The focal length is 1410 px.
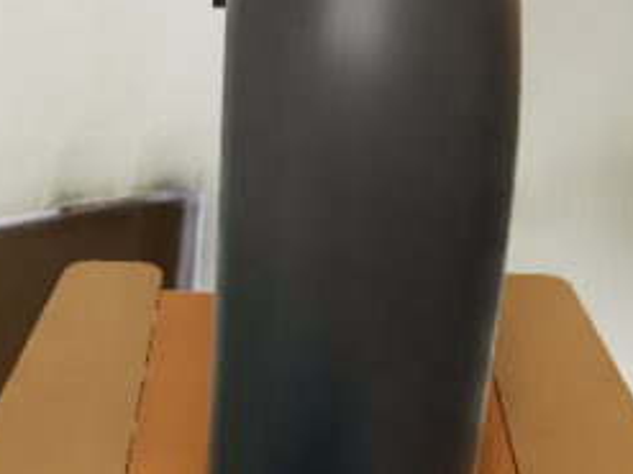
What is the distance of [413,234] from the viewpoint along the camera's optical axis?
0.037m

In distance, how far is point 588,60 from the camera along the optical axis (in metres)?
0.266

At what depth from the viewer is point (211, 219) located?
0.304 m

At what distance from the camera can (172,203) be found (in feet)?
0.998

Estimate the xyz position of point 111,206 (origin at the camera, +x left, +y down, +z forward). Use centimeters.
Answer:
(4.6, -0.7, 31.3)

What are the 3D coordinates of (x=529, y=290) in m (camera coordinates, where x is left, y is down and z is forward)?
(-0.009, 0.002, 0.062)

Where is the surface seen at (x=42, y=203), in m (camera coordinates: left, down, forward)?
(0.065, -0.008, 0.334)

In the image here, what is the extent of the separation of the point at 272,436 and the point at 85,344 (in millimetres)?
19

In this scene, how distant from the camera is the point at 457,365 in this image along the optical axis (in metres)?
0.039

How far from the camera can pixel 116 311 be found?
0.193 feet

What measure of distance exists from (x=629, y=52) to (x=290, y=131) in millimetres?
235

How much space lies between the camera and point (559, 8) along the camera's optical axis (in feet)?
0.896

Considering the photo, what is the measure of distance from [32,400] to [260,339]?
0.017 m

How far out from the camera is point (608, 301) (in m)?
0.249

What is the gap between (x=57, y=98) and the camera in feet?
1.124
